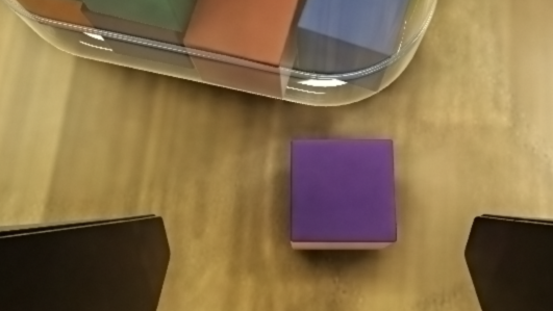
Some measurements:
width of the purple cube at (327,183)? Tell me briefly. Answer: Maybe 2.5 centimeters.
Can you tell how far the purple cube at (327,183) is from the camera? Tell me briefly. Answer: Around 12.5 centimeters.
